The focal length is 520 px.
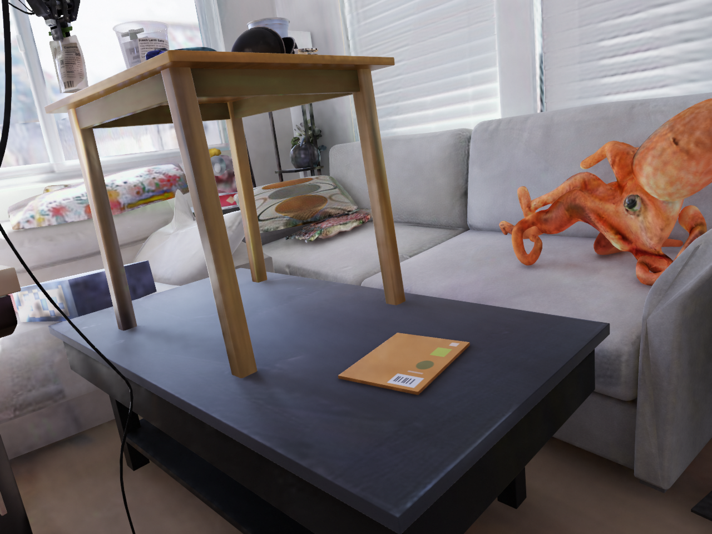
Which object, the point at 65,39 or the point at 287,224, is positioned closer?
the point at 65,39

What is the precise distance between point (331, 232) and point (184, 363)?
4.021ft

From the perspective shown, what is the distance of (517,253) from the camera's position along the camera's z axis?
1451 mm

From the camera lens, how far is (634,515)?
102.4cm

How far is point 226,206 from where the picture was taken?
8.394 feet

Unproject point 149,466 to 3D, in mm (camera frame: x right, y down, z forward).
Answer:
(-552, 535, 1386)

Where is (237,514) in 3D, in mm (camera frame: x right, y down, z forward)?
(-228, 478, 998)

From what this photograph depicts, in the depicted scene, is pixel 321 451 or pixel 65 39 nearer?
pixel 321 451

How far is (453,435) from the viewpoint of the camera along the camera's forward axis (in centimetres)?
66.1

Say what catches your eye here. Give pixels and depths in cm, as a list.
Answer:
- flat orange-brown rectangle (415,369): 84.2 cm
- drink pouch (66,56): 109.9 cm
- fringed scarf (334,223): 218.9 cm
- patterned cushion (319,193): 232.8 cm
- potted plant (298,161): 291.5 cm

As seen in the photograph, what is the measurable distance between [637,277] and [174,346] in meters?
1.067

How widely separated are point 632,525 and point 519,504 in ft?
0.682

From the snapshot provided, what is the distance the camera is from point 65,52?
43.36 inches

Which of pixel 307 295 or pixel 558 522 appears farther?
pixel 307 295

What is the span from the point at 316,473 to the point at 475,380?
0.983ft

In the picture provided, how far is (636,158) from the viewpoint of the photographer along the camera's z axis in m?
1.115

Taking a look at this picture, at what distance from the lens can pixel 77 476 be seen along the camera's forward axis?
54.36 inches

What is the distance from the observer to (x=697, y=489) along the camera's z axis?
1072mm
